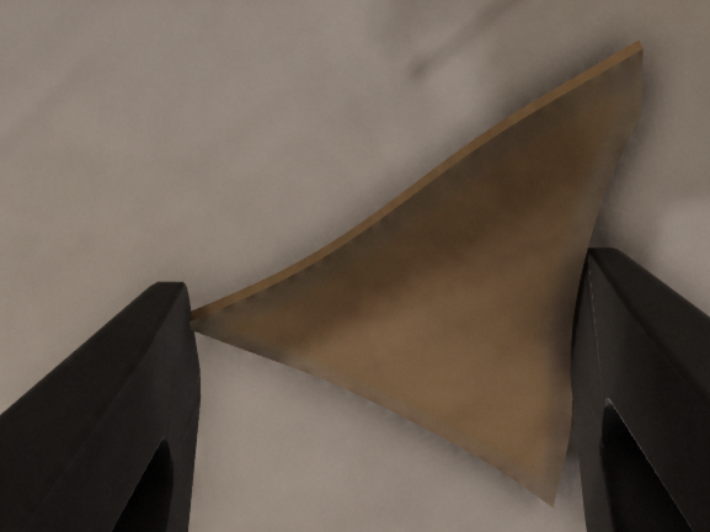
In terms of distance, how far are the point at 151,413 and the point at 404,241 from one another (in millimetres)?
26

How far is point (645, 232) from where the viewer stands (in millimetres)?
105

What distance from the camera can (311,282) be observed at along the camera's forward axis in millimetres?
92

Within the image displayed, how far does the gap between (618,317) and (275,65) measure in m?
0.054

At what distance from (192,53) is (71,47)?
0.65 inches

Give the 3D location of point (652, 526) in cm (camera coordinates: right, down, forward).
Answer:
(2.4, 2.1, 8.2)

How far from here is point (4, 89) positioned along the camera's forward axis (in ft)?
0.421

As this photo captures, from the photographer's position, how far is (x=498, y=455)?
0.107 m

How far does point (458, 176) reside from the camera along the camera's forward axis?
8.5cm

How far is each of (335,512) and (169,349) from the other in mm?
50

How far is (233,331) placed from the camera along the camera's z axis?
0.316ft

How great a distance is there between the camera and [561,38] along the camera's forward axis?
103mm

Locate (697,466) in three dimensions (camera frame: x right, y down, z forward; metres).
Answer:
(0.021, 0.013, 0.063)

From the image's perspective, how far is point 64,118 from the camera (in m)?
0.126

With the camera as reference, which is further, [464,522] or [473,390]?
[464,522]

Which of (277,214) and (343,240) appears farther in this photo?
(277,214)

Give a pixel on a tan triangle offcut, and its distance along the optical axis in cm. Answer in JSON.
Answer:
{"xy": [458, 297], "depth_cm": 9.4}
